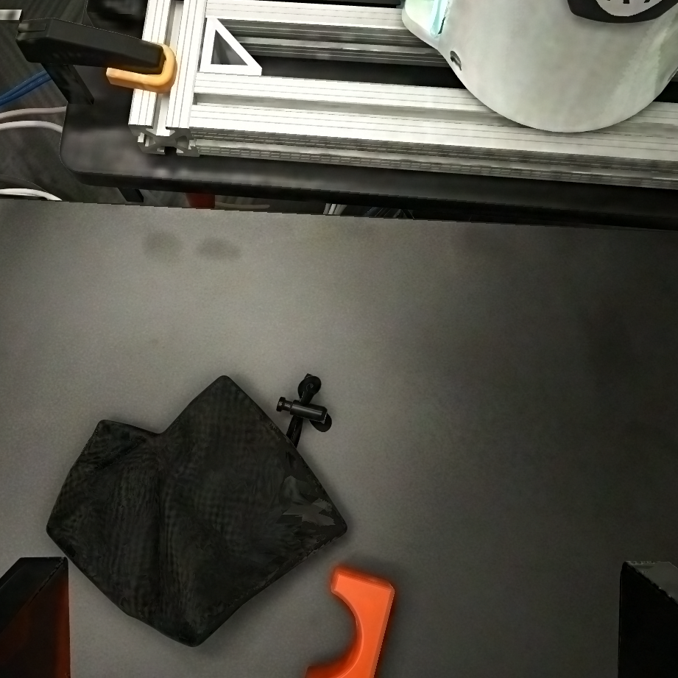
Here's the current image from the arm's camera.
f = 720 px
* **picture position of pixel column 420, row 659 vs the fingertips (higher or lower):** Lower.
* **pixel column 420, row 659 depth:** 36 cm.
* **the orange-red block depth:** 34 cm.
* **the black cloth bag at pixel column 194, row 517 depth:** 36 cm.
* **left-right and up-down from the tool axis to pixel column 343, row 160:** Right by 2 cm and up by 12 cm.
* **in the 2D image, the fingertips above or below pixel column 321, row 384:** Below.
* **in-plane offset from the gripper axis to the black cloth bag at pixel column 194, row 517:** Left by 6 cm and down by 7 cm.
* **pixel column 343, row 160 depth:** 45 cm.
